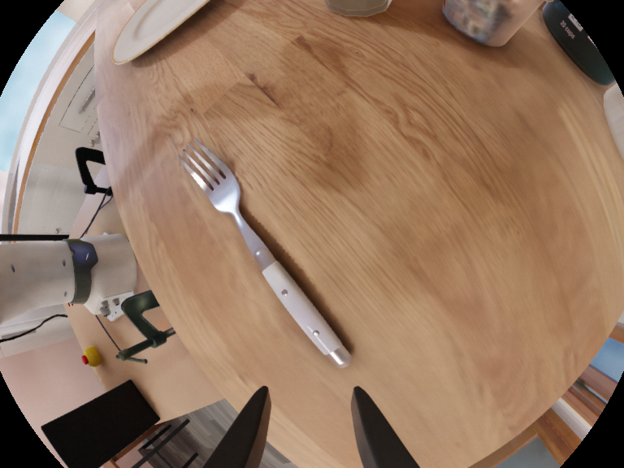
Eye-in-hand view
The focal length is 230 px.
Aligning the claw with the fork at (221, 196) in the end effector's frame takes 2.7 in left and 3.3 in up.
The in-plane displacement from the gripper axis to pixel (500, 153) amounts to 5.4 in right and 4.8 in up.
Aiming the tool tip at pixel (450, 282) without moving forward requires 3.6 in right and 1.3 in up.
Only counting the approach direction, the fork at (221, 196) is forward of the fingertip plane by 3.9 in.
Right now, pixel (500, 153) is 7.7 in from the gripper tips.
